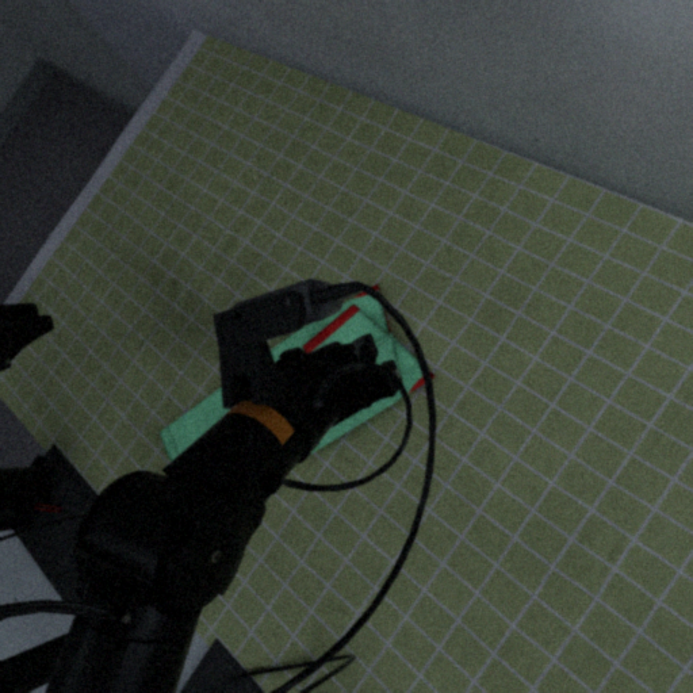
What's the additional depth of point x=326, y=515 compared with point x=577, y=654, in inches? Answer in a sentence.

It's 4.5 inches deeper.

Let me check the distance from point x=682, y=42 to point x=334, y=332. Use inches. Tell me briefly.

roughly 17.9 inches

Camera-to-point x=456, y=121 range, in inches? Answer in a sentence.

That's 24.9 inches.

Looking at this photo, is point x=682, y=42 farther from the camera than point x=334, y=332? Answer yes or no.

No.

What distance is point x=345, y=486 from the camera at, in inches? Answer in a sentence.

It's 10.4 inches away.

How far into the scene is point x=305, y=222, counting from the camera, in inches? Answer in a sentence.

Point x=305, y=222 sits about 27.6 inches away.

